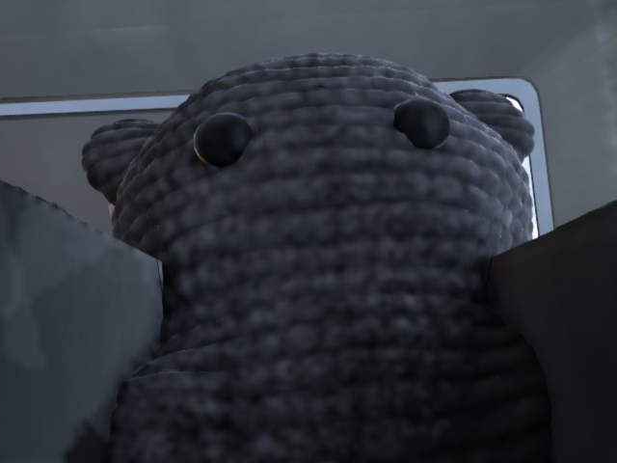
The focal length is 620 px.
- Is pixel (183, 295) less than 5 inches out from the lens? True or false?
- true
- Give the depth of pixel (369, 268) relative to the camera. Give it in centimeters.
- In this image, the depth of pixel (369, 268) is roughly 6.6 centimeters.
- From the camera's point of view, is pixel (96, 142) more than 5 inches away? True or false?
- false
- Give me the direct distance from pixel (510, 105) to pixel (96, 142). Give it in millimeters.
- The actual distance between pixel (510, 105) and pixel (96, 142) is close to 68 millimeters.
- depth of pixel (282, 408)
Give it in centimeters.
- Pixel (282, 408) appears at a camera distance of 5.8 centimeters.
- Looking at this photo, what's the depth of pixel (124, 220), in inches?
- The range from the camera to pixel (124, 220) is 3.1 inches.
